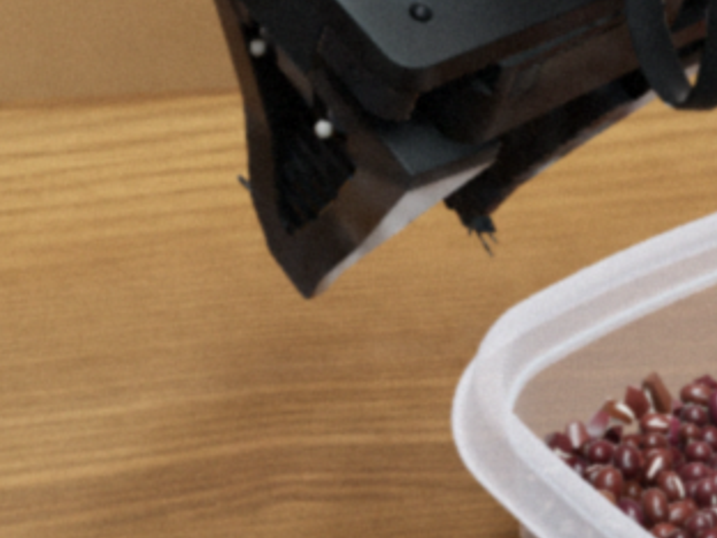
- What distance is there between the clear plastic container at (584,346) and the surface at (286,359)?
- About 11.2 centimeters.
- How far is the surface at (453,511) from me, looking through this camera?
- About 72.2 centimeters.
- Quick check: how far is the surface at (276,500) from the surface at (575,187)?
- About 15.9 centimeters.
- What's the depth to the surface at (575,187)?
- About 83.6 centimeters.
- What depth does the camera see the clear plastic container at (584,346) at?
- About 67.4 centimeters.
